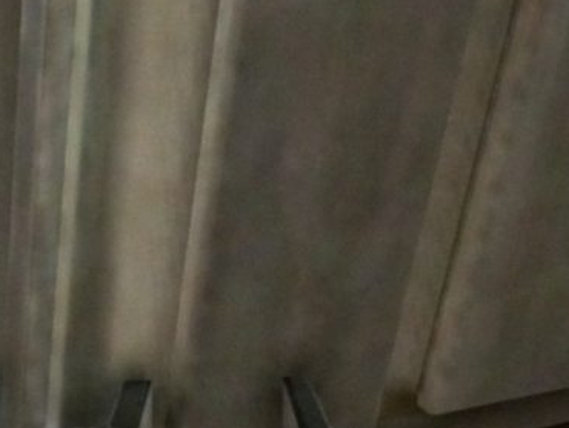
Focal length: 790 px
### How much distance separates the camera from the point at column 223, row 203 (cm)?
17.2 cm

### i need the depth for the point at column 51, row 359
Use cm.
16.4 cm

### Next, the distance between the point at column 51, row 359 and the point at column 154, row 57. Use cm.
6.8 cm

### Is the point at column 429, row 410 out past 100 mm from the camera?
yes

